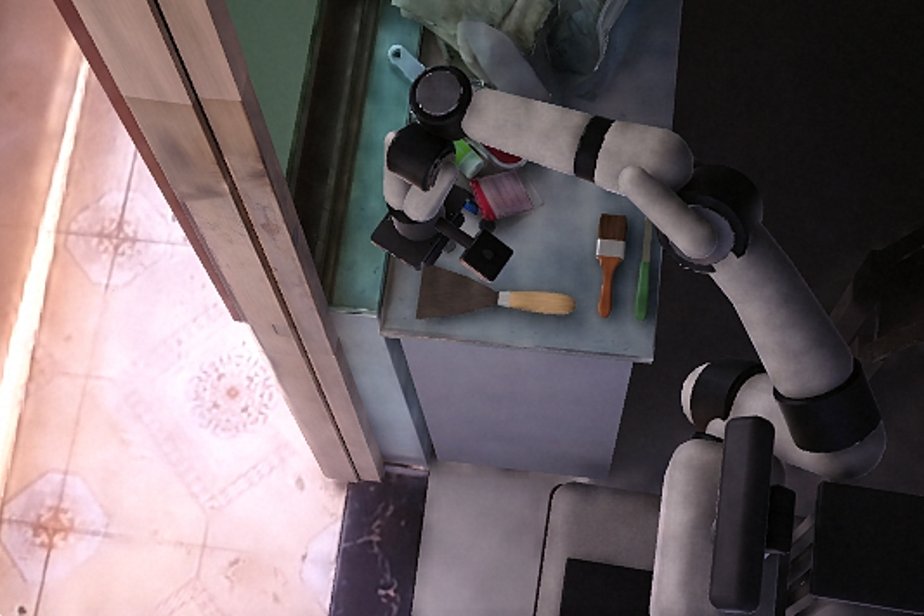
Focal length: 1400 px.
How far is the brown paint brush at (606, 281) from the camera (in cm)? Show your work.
Physical size ≈ 13.6 cm
Edge pixels: (603, 317), (614, 215)
Size in the image = sqrt((614 - 603)^2 + (317 - 215)^2) = 103 px
Depth = focal length * physical size / size in the image = 1400 * 13.6 / 103 = 184.9 cm
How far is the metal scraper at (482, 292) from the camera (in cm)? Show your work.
Physical size ≈ 16.2 cm
Edge pixels: (419, 292), (547, 292)
Size in the image = 547 - 419 = 128 px
Depth = focal length * physical size / size in the image = 1400 * 16.2 / 128 = 177.2 cm
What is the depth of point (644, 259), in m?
1.775
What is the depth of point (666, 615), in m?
1.389
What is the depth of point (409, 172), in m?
1.406
